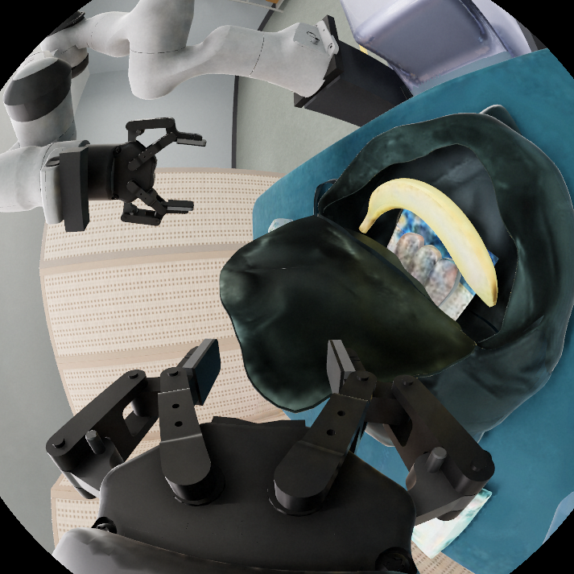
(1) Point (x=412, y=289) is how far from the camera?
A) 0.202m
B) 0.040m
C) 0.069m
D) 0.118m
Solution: A
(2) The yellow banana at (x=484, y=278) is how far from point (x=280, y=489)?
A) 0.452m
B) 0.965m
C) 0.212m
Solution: C
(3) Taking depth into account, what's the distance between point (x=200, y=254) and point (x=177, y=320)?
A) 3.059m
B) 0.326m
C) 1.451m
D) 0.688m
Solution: B
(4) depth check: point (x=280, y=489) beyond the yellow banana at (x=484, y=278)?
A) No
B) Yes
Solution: A
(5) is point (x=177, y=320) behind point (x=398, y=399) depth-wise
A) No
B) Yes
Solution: B
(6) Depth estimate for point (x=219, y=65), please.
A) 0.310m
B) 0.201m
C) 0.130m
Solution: A
